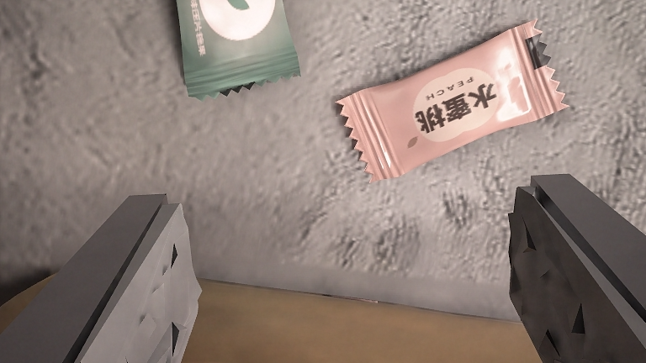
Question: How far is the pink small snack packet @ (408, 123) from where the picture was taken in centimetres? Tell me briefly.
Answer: 14.2 cm from the camera.

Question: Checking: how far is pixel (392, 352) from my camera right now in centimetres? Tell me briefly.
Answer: It's 11.0 cm away.

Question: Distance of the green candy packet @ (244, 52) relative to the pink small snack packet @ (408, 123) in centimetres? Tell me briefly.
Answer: 4.2 cm or so.

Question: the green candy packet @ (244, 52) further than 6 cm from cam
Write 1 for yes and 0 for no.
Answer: 1

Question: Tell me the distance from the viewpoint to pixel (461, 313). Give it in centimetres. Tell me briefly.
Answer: Maybe 15.4 cm.

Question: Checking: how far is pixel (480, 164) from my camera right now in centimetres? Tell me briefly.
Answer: 14.8 cm from the camera.

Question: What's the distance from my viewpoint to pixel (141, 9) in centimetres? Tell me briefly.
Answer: Approximately 14.3 cm.

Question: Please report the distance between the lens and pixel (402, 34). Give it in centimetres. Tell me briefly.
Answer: About 14.3 cm from the camera.

